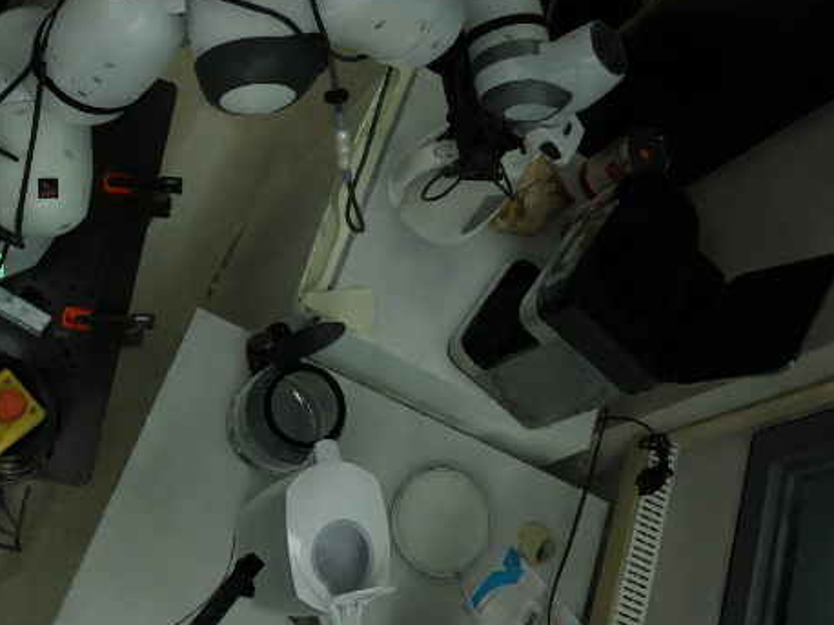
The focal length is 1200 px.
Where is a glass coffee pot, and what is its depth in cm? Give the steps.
Pixel: (268, 443)
Edges: (285, 322), (285, 473)
Apparent span = 473 - 322 = 151 px
Physical span ≈ 21.4 cm
Distance = focal length * physical span / apparent span = 1200 * 21.4 / 151 = 170.1 cm
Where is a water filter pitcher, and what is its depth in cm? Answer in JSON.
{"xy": [255, 523], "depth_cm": 161.4}
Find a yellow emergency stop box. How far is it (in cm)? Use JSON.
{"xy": [6, 403], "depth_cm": 144.4}
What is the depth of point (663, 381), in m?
1.546
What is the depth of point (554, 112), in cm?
141.2
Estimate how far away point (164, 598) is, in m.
1.651
